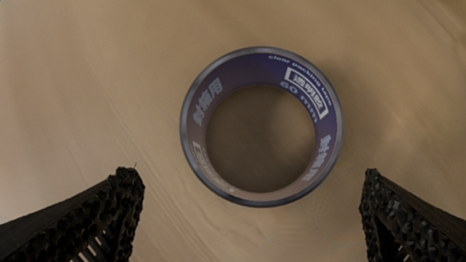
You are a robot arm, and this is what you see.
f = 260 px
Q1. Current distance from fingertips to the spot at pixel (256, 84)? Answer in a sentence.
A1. Measured from the fingertips, the spot at pixel (256, 84) is 10.0 centimeters away.

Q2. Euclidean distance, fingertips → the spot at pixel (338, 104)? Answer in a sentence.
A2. The straight-line distance between the gripper tips and the spot at pixel (338, 104) is 6.3 centimeters.

